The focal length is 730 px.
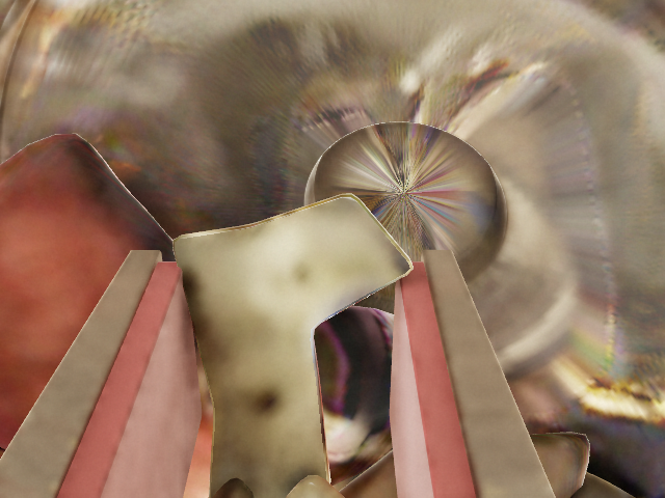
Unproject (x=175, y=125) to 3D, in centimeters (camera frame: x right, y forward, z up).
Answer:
(-3.1, 14.5, 2.5)

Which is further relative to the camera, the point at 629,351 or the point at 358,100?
the point at 629,351

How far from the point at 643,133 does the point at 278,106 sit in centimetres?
6.9

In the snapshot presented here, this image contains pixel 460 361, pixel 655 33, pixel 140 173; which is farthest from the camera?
pixel 140 173

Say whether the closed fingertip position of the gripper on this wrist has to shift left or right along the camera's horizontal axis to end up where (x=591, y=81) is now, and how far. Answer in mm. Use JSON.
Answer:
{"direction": "right", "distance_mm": 52}

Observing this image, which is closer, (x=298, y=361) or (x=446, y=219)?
(x=298, y=361)

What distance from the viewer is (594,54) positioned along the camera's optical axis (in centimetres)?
12.9

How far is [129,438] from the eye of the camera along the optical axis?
0.199 feet

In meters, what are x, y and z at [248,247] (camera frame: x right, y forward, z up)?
(-0.009, 0.080, 0.000)

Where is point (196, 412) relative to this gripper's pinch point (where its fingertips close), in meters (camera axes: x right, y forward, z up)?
(-0.012, 0.001, -0.009)

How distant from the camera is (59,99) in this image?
134 mm

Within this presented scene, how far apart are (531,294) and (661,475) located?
2.05 inches

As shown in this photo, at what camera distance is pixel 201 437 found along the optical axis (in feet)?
0.469

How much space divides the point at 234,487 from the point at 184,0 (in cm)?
8.7

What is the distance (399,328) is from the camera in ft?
0.262

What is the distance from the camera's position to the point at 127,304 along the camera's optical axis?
74 mm

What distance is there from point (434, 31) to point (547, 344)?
3.06 inches

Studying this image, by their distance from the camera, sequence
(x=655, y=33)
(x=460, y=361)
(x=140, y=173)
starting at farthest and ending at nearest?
(x=140, y=173)
(x=655, y=33)
(x=460, y=361)

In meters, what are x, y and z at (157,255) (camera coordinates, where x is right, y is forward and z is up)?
(-0.020, 0.083, -0.001)

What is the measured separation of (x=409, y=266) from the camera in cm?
7.8

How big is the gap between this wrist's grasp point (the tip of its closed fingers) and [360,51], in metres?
0.065

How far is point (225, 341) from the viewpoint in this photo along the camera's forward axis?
0.268 feet

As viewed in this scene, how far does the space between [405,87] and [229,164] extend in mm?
39

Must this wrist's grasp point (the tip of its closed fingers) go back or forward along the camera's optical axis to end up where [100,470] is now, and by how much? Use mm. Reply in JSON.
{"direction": "back", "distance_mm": 35}

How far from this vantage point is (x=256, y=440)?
0.269 ft

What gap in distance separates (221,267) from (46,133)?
0.242ft

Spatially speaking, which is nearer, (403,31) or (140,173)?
(403,31)
